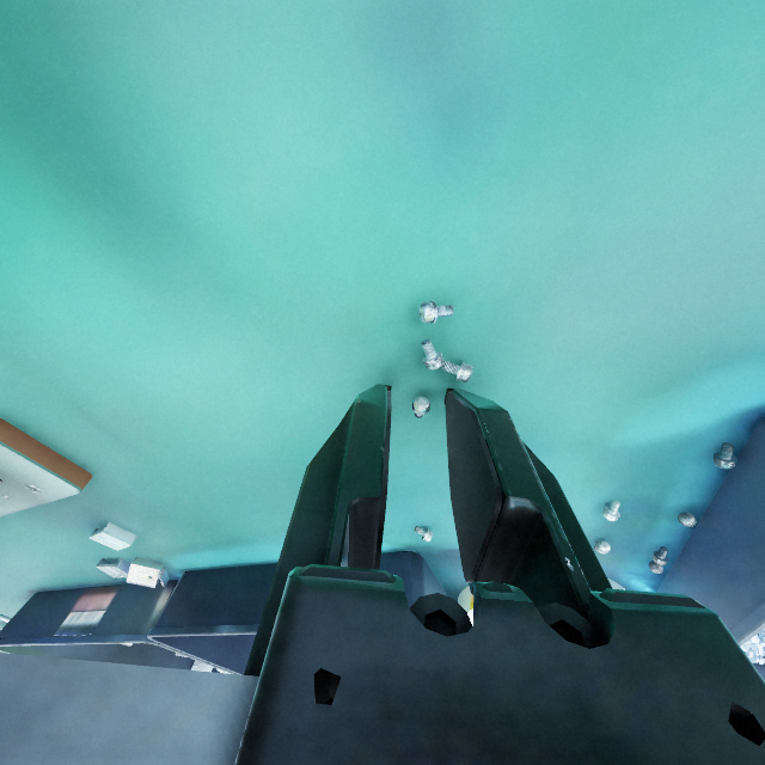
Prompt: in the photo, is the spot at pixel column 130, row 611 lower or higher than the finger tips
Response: lower

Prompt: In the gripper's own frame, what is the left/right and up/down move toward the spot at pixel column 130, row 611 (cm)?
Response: left 17.6 centimeters and down 18.4 centimeters

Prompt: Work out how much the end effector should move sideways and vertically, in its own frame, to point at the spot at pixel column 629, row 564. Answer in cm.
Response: right 11.2 centimeters and down 11.0 centimeters

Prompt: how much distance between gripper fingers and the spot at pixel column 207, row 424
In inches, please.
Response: 3.1 inches

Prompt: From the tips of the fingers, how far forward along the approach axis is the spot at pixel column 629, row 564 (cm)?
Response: 1.7 centimeters

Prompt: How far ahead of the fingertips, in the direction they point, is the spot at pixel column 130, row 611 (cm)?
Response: 1.4 centimeters

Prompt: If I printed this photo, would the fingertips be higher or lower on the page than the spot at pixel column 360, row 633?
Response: higher

